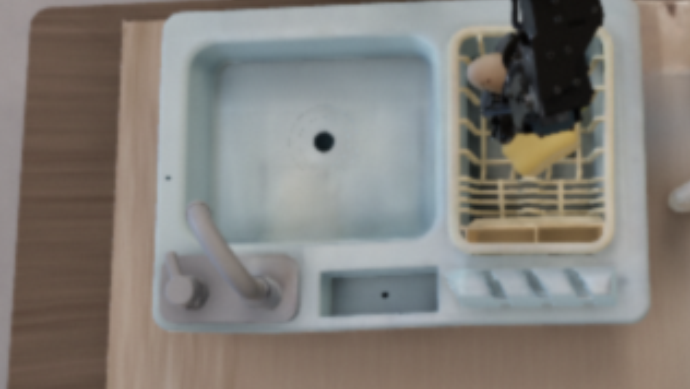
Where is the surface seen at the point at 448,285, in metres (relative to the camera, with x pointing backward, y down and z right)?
(-0.912, 0.071, 0.081)

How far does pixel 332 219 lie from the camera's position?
3.251ft

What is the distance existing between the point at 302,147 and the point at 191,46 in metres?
0.13

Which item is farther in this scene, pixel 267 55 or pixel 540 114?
pixel 267 55

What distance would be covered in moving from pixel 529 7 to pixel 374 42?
25.0 centimetres

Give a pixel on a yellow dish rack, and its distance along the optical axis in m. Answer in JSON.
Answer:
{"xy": [527, 237], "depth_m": 0.941}

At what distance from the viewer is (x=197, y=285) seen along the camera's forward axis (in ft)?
2.99

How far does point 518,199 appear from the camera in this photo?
0.94 meters

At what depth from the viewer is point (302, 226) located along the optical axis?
99.5cm

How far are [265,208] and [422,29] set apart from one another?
0.670 ft

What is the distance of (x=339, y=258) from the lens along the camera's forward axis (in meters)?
0.93

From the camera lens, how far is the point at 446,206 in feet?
3.02

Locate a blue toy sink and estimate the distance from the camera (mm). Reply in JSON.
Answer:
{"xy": [274, 202], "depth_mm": 1002}

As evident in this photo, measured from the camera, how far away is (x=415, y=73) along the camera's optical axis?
3.274 feet

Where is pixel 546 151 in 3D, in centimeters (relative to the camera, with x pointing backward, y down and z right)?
(-92.5, -3.4, 16.2)

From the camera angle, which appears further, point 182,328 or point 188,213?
point 182,328

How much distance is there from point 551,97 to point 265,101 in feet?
1.11

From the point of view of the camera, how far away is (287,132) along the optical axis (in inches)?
39.75

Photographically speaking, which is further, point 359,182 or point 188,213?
point 359,182
